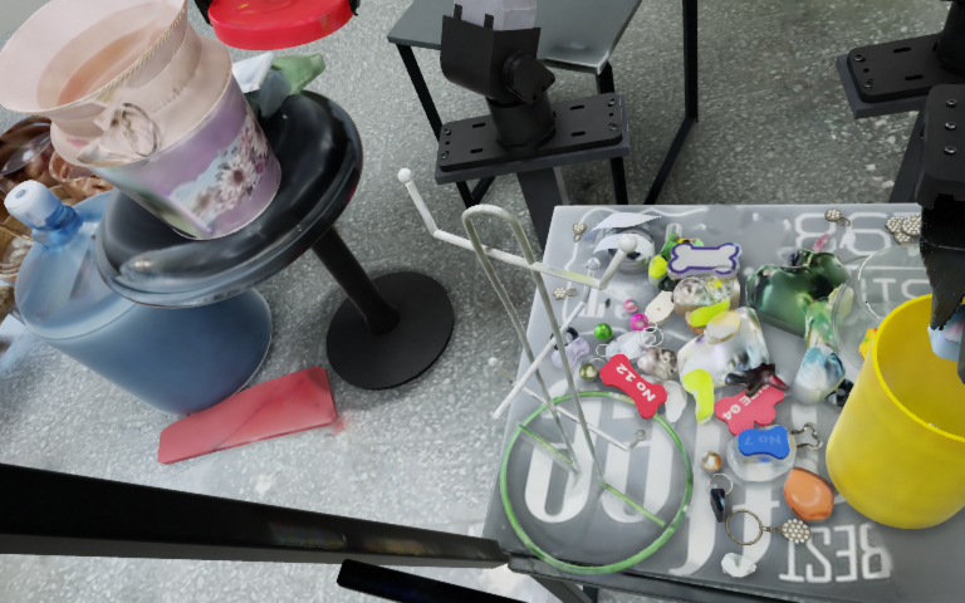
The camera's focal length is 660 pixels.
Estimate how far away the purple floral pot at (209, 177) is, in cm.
63.6
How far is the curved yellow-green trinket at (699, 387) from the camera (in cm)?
47.1
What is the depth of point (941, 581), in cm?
40.1
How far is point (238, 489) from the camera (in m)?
1.023
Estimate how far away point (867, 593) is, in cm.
40.8
